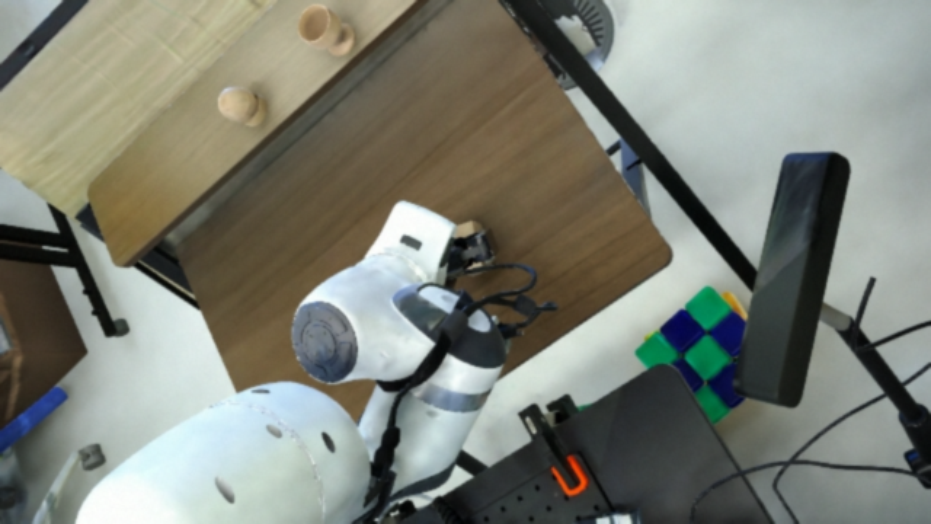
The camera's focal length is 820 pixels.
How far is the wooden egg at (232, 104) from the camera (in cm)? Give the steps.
Real size ≈ 4.7 cm
Opposite edges: (218, 104), (257, 104)
Size in pixels = 257 − 218 = 39 px
Distance from the camera = focal length × real size ÷ size in pixels = 820 × 4.7 ÷ 39 = 98.8 cm
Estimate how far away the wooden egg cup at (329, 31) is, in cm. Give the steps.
Real size ≈ 7.1 cm
Opposite edges: (299, 17), (354, 44)
Size in pixels = √((354 − 299)² + (44 − 17)²) = 61 px
Distance from the camera = focal length × real size ÷ size in pixels = 820 × 7.1 ÷ 61 = 95.4 cm
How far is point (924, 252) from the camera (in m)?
1.437
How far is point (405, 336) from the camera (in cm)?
68.7
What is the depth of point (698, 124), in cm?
163.7
